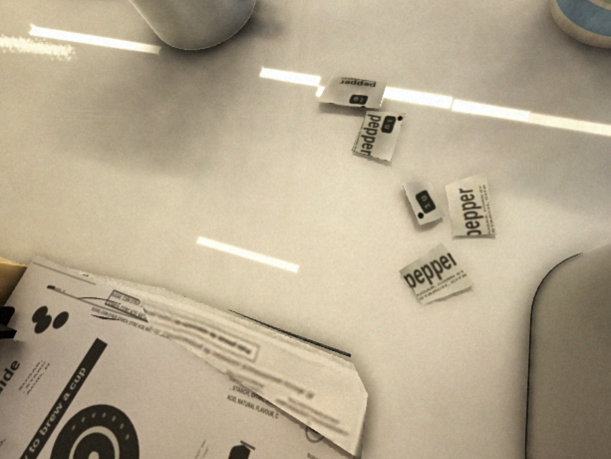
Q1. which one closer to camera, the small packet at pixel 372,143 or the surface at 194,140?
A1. the small packet at pixel 372,143

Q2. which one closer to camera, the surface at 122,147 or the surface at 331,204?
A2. the surface at 331,204

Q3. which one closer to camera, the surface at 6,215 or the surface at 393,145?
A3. the surface at 393,145

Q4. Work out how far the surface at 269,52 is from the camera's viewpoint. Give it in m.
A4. 0.221 m

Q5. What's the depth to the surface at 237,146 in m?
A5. 0.207 m

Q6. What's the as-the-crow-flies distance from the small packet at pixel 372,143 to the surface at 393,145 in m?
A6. 0.012 m

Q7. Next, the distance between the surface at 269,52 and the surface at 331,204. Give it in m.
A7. 0.114 m

